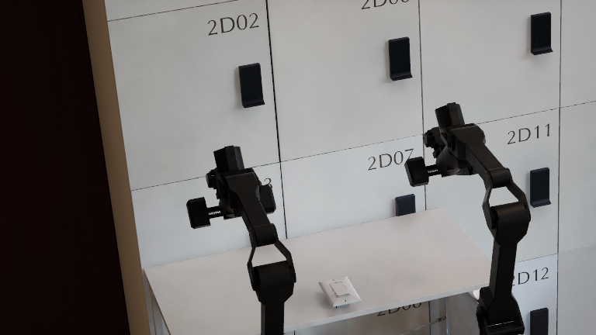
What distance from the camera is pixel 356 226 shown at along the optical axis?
3612 mm

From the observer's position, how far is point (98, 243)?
3962 millimetres

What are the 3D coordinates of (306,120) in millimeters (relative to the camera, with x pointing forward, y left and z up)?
(3469, -22, 116)

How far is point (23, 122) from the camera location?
147.70 inches

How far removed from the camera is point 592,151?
12.318ft

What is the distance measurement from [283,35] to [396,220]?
1.972 ft

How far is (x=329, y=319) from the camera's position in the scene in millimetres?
3233

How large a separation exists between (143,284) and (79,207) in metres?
0.473

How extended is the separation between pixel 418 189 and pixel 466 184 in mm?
133

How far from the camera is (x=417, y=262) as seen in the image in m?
3.428

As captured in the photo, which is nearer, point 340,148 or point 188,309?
point 188,309

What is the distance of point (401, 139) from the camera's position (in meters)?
3.569

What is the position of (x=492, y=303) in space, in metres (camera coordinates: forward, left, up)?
(2.934, -0.406, -0.285)

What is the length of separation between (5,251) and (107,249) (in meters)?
0.284

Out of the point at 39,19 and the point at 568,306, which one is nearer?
the point at 39,19

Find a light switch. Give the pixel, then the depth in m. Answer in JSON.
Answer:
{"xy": [341, 289], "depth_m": 3.269}

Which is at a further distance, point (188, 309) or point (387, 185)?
point (387, 185)

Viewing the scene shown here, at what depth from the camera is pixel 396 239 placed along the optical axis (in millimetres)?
3539
